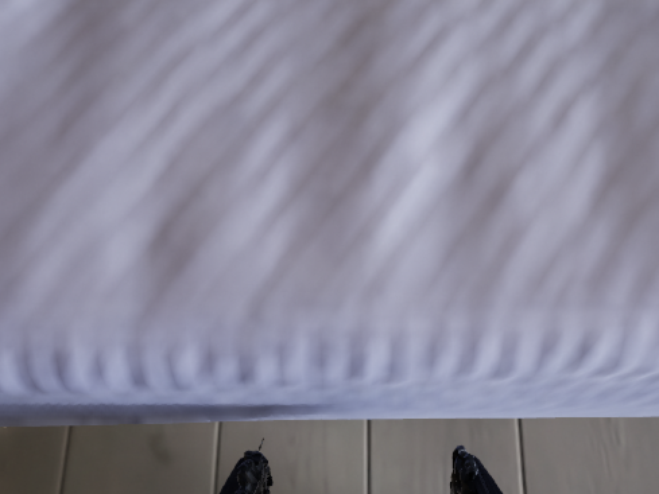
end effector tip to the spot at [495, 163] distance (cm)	6.7
